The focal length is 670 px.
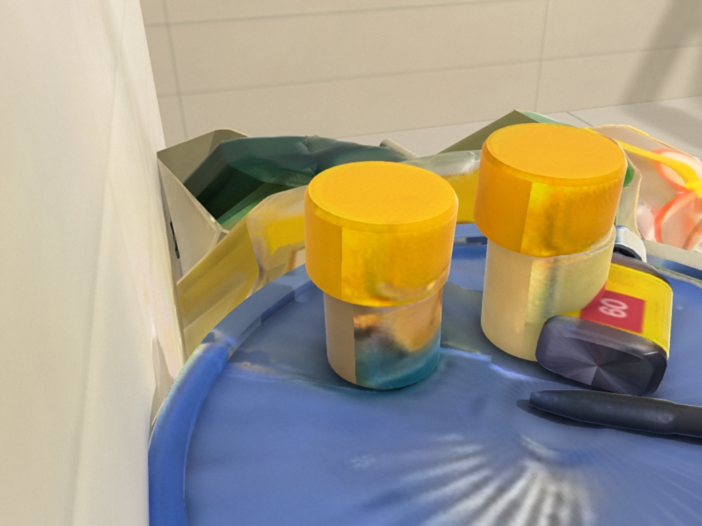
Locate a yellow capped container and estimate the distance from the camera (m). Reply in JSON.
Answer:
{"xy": [540, 298], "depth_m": 0.200}

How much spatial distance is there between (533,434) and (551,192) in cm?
6.8

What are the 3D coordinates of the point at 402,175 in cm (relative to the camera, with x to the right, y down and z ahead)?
(1.5, -2.6, 19.9)

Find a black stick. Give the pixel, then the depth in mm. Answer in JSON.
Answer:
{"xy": [672, 415], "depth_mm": 180}

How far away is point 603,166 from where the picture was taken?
18.6cm

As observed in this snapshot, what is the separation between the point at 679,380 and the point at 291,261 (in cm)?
22.2

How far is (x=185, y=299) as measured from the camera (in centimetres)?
47.9

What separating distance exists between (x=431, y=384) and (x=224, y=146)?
1.074ft

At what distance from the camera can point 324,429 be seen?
192 mm

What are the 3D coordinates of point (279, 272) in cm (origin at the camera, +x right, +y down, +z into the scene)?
(-4.0, 0.5, 37.8)

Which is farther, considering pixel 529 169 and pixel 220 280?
pixel 220 280

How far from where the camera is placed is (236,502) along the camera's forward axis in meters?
0.172

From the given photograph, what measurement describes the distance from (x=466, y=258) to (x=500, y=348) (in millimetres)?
63

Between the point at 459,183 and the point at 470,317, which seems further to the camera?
the point at 459,183

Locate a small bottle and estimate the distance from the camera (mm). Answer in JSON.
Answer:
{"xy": [627, 350], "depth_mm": 190}

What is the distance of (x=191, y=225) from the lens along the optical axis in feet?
1.626

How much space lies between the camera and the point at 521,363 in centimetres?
21.2

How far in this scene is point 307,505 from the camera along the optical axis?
17.0cm

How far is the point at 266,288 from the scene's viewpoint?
9.75 inches

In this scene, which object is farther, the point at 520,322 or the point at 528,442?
the point at 520,322
